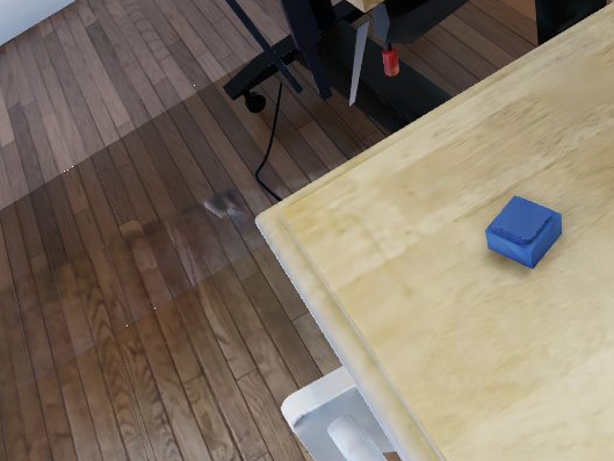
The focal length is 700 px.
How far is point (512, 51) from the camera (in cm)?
184.5
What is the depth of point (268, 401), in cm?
149.2
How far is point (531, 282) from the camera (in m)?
0.418
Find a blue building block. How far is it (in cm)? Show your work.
Position in the image: (525, 231)
Edge pixels: (495, 217), (553, 244)
Span in the image = √((553 − 495)² + (244 − 217)²) = 64 px
True span ≈ 3.9 cm
Depth = focal length × true span ÷ span in the image = 700 × 3.9 ÷ 64 = 42.7 cm
